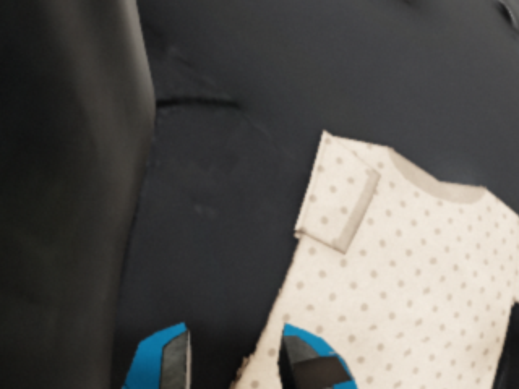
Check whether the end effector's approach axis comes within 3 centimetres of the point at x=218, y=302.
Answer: no
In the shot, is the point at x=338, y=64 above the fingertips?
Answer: Yes.
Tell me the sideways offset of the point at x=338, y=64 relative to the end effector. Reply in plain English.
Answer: The left/right gap between the gripper fingers and the point at x=338, y=64 measures 14.9 centimetres to the right.
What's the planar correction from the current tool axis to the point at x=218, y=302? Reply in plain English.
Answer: The in-plane displacement from the gripper axis to the point at x=218, y=302 amounts to 1.2 centimetres to the left and 4.5 centimetres down.
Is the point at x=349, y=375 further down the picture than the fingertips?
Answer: Yes.
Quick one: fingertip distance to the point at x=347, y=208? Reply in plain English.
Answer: From the fingertips, the distance to the point at x=347, y=208 comes to 20.7 centimetres.
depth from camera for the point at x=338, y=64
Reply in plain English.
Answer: Relative to the camera, the point at x=338, y=64 sits at a depth of 41.2 centimetres.
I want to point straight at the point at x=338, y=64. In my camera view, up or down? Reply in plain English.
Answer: Seen from the hand camera, aiming at the point at x=338, y=64 calls for a shift up.
